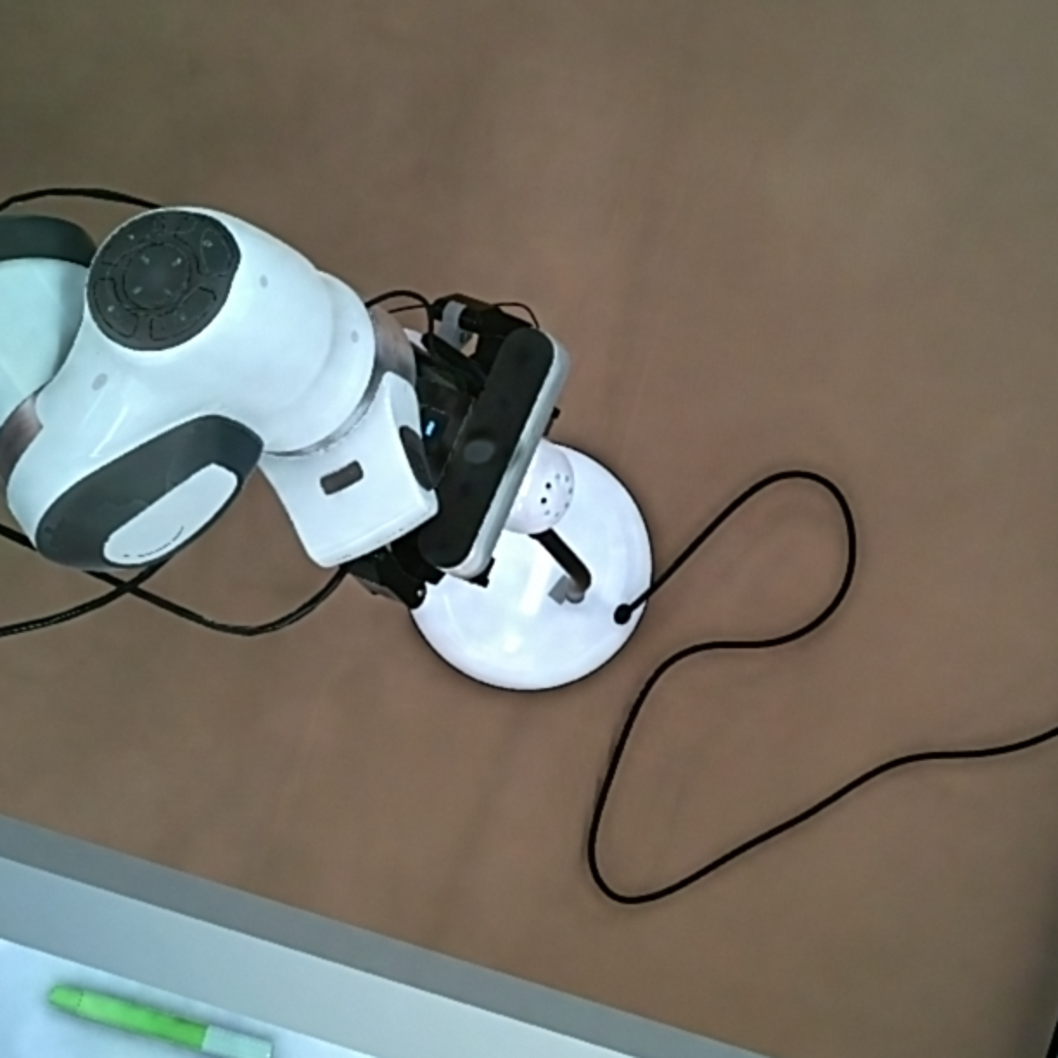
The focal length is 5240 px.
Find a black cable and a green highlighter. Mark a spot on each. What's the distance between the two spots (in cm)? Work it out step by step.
Black cable: at (1013, 747), depth ≈ 293.8 cm
Green highlighter: at (106, 1007), depth ≈ 294.5 cm
Gap across the image ≈ 53.0 cm
Depth gap = 294.5 - 293.8 = 0.7 cm
Distance = √(gap across the image² + depth gap²) = √(53.0² + 0.7²) = 53.0 cm
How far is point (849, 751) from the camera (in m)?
2.98
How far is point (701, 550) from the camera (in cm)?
298.1
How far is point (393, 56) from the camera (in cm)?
299.8
